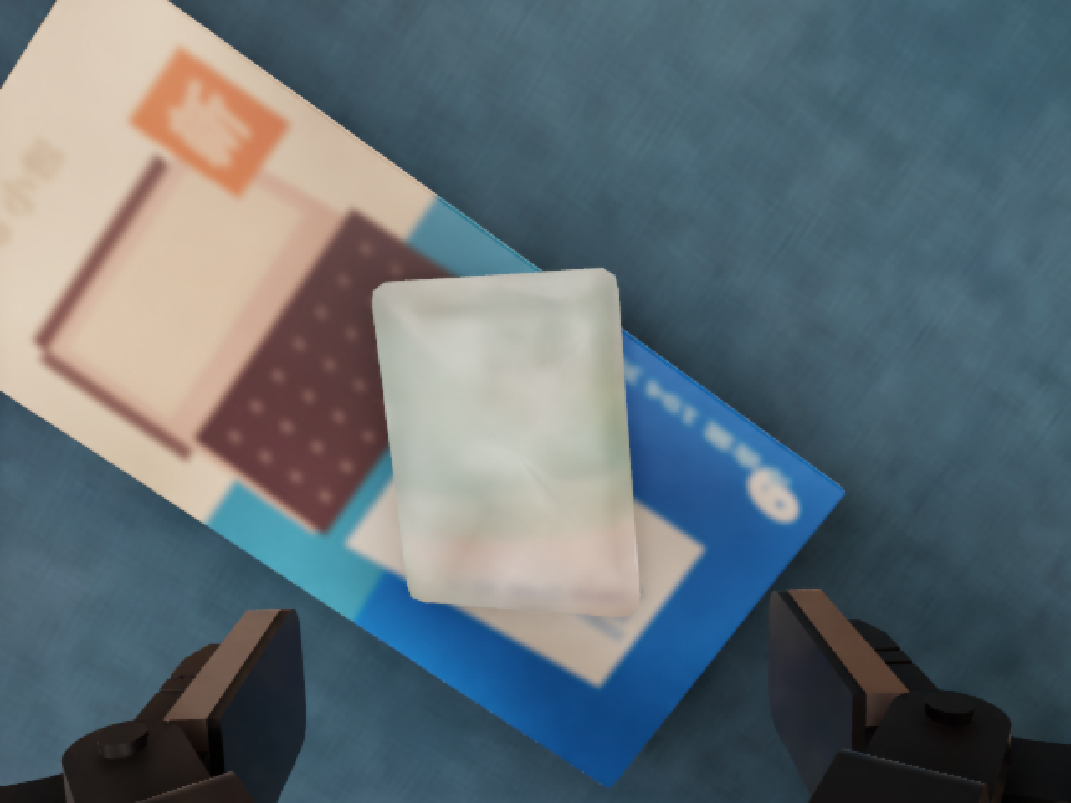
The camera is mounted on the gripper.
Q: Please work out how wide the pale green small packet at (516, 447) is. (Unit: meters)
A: around 0.056m
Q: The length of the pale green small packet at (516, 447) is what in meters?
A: around 0.079m
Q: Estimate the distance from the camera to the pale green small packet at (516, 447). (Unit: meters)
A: around 0.223m
